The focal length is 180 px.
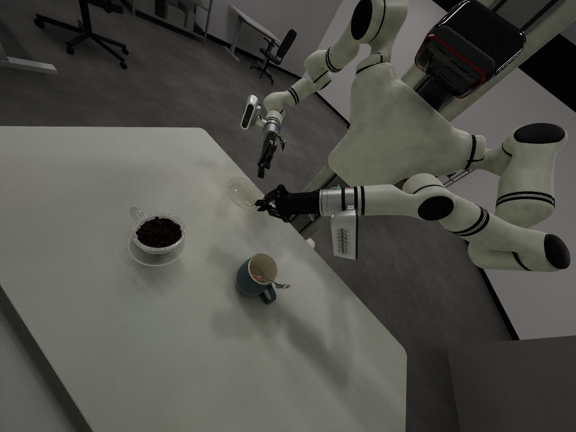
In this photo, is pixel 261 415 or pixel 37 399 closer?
pixel 37 399

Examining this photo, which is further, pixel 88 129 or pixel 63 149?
pixel 88 129

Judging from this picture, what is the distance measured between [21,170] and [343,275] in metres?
1.942

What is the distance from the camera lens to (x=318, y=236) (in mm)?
1941

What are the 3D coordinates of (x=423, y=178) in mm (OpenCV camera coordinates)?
(242, -68, 312)

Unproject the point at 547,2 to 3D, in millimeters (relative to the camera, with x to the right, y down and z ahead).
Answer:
(547, -450, 370)

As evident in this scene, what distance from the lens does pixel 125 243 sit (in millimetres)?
386

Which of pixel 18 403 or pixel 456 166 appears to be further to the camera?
pixel 456 166

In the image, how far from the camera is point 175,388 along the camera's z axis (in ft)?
0.998

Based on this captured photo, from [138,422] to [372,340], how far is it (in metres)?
0.605

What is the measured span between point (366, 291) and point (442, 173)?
5.538ft

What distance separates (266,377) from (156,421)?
192 mm

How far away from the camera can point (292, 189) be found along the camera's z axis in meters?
2.223

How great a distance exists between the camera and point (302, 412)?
377 mm

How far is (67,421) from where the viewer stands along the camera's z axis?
259 millimetres

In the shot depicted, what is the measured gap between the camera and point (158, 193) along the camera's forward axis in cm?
49.1

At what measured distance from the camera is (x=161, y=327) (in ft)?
1.112
